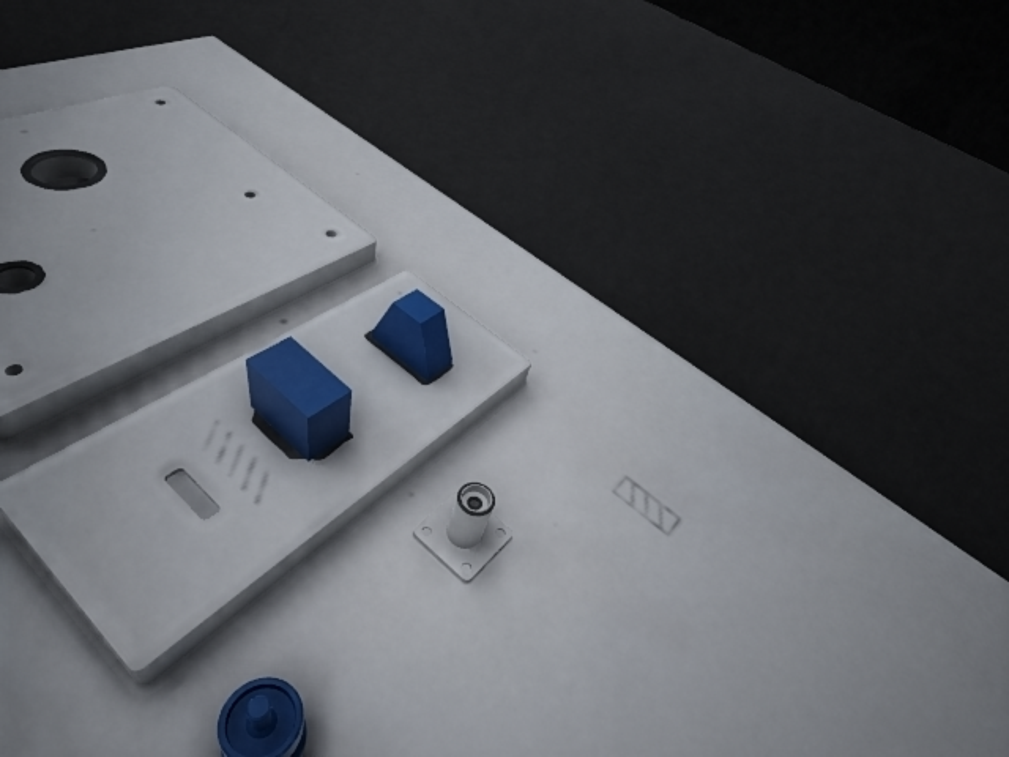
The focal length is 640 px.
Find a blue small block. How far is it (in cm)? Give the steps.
Position in the image: (410, 335)
Endpoints: (388, 307), (452, 358)
Size in pixels = √((452 - 388)² + (358 - 307)²) = 82 px
Real size ≈ 2.2 cm
Depth = focal length · real size / size in pixels = 640 · 2.2 / 82 = 17.2 cm
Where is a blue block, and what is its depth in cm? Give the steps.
Position in the image: (298, 393)
Endpoints: (256, 353), (341, 439)
Size in pixels = √((341 - 256)² + (439 - 353)²) = 121 px
Real size ≈ 2.7 cm
Depth = focal length · real size / size in pixels = 640 · 2.7 / 121 = 14.3 cm
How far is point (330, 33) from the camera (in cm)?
33.0
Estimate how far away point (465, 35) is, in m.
0.37
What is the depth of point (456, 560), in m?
0.14
